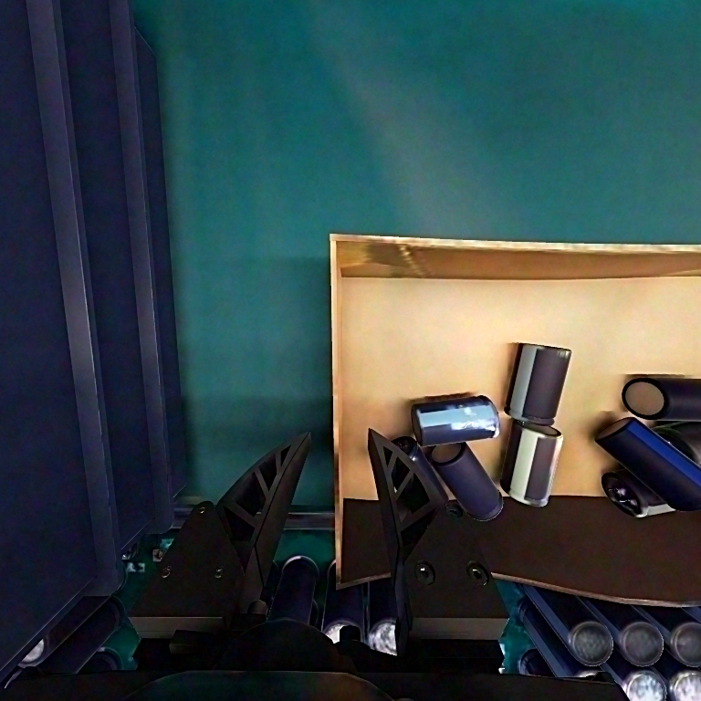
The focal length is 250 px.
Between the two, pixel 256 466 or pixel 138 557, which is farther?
pixel 138 557

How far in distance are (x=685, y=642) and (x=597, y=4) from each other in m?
0.506

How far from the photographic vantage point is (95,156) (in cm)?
15.2

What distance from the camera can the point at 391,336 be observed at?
219mm

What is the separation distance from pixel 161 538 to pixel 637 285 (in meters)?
0.509

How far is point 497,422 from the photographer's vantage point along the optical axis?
0.633ft

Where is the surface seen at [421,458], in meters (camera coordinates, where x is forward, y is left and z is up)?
(0.205, -0.058, -0.089)

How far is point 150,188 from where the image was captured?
0.633 ft

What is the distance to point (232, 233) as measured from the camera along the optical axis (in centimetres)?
21.5

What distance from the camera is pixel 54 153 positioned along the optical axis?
127 mm

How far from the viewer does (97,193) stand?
153 millimetres

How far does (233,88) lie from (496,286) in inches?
10.62

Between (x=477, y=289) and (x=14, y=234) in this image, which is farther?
(x=477, y=289)

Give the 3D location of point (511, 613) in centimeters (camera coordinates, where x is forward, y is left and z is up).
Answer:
(25.6, -16.6, -27.1)

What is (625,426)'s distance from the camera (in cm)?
20.2

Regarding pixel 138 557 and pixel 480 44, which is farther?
pixel 138 557

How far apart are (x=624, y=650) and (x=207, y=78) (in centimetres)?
56.1
